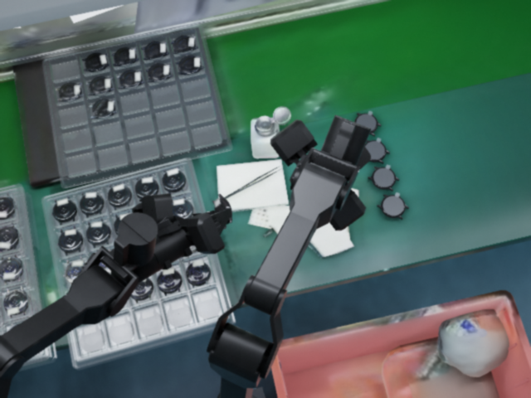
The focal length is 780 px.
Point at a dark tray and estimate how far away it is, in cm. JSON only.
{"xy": [163, 134], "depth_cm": 150.9}
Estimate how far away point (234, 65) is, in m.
1.594
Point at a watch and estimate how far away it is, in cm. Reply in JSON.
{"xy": [188, 67], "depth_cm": 155.3}
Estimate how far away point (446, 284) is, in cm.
217.0
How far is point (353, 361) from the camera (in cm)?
185.5
